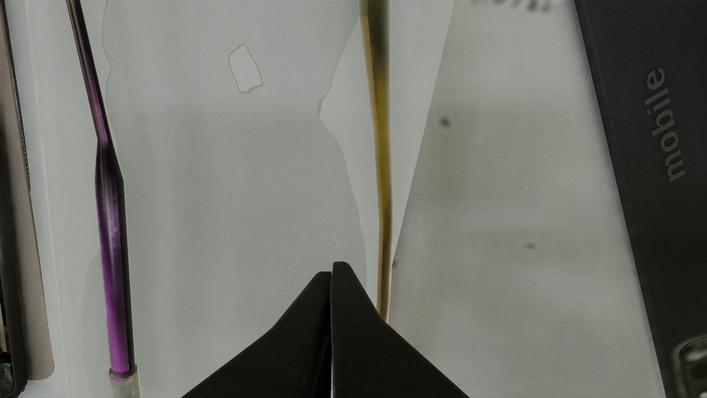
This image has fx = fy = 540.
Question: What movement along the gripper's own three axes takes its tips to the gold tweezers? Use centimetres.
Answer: 1 right, then 5 up, then 1 forward

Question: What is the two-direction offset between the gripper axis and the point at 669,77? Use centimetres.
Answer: 8 right, then 4 up

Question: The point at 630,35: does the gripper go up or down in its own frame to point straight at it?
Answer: up

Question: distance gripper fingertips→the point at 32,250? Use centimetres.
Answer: 9

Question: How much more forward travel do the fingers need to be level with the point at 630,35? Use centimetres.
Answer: 3

